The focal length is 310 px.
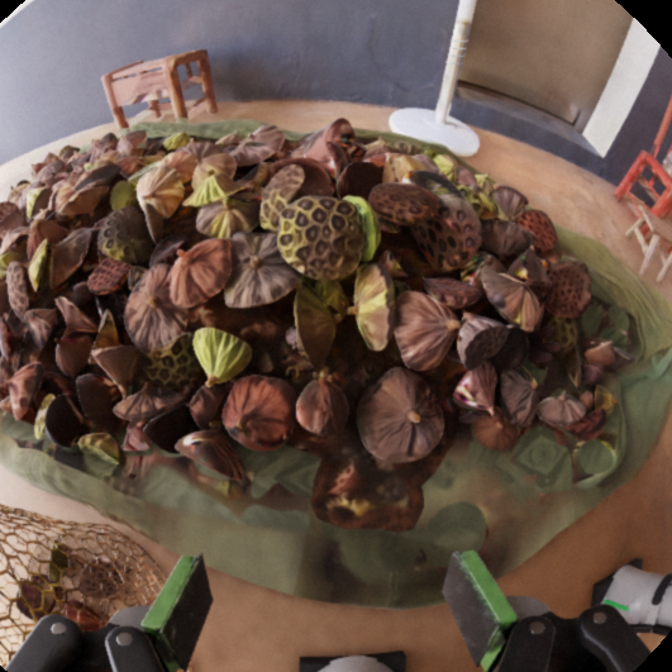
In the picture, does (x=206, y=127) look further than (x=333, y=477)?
Yes

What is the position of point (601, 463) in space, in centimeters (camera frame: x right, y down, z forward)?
(53.2, 24.6, 42.4)

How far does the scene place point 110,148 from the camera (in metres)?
0.71

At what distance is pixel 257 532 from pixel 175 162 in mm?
665

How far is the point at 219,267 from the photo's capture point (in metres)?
0.38

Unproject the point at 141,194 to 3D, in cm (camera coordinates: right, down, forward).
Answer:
(-34.9, -26.1, 44.9)

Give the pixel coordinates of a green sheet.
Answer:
[534, 461]

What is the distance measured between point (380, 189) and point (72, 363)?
23.84 inches

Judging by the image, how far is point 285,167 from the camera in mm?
428

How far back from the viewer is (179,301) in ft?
1.26

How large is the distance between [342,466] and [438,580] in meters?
0.24

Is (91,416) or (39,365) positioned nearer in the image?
(91,416)

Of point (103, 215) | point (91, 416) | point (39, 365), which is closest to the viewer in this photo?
point (91, 416)

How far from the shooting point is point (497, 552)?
1.238 feet

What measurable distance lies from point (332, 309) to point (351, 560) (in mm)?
376

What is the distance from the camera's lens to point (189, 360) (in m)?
0.45

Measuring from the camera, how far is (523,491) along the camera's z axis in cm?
43.8

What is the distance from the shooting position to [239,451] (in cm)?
44.9
